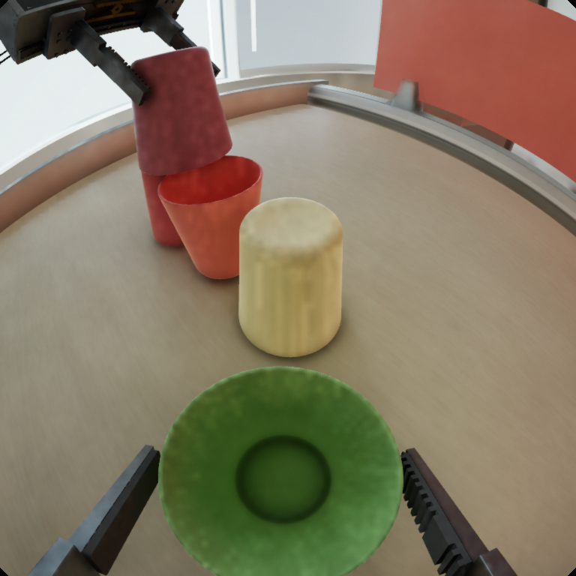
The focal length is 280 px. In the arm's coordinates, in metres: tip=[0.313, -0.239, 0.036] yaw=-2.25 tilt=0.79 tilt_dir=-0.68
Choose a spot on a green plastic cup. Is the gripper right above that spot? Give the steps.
Green plastic cup: at (252, 459)
Where the gripper would land: (281, 474)
Offset right in the picture ≈ -0.018 m
Offset up in the picture ≈ 0.009 m
Picture right, in the arm's axes = (cos(yaw), sin(yaw)) = (cos(-2.25), sin(-2.25)) = (-0.628, -0.778)
Picture up, in the arm's axes = (-sin(yaw), cos(yaw)) = (0.778, -0.628)
Move = offset right × picture right + offset up × picture up = -0.018 × (-0.628, -0.778) + 0.009 × (0.778, -0.628) = (0.018, 0.008) m
New position = tip + move = (0.313, -0.239) + (0.018, 0.008) = (0.331, -0.231) m
Distance to move = √(0.018² + 0.008²) = 0.01970 m
Lined up (within 0.02 m)? 0.01970 < 0.02, so yes
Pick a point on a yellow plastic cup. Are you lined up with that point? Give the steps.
Yellow plastic cup: at (297, 288)
Where the gripper would land: (281, 474)
Offset right in the picture ≈ 0.008 m
Offset up in the picture ≈ 0.086 m
Picture right, in the arm's axes = (cos(yaw), sin(yaw)) = (cos(-2.25), sin(-2.25)) = (-0.628, -0.778)
Picture up, in the arm's axes = (-sin(yaw), cos(yaw)) = (0.778, -0.628)
Move = offset right × picture right + offset up × picture up = 0.008 × (-0.628, -0.778) + 0.086 × (0.778, -0.628) = (0.062, -0.060) m
New position = tip + move = (0.313, -0.239) + (0.062, -0.060) = (0.375, -0.299) m
Distance to move = √(0.062² + (-0.060)²) = 0.086 m
Lined up (within 0.02 m)? 0.086 ≥ 0.02, so no
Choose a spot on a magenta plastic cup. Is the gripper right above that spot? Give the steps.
Magenta plastic cup: at (163, 143)
Where the gripper would land: (281, 474)
Offset right in the picture ≈ -0.078 m
Offset up in the picture ≈ 0.166 m
Picture right, in the arm's axes = (cos(yaw), sin(yaw)) = (cos(-2.25), sin(-2.25)) = (-0.628, -0.778)
Picture up, in the arm's axes = (-sin(yaw), cos(yaw)) = (0.778, -0.628)
Move = offset right × picture right + offset up × picture up = -0.078 × (-0.628, -0.778) + 0.166 × (0.778, -0.628) = (0.178, -0.044) m
New position = tip + move = (0.313, -0.239) + (0.178, -0.044) = (0.491, -0.283) m
Distance to move = √(0.178² + (-0.044)²) = 0.183 m
Lined up (within 0.02 m)? 0.183 ≥ 0.02, so no
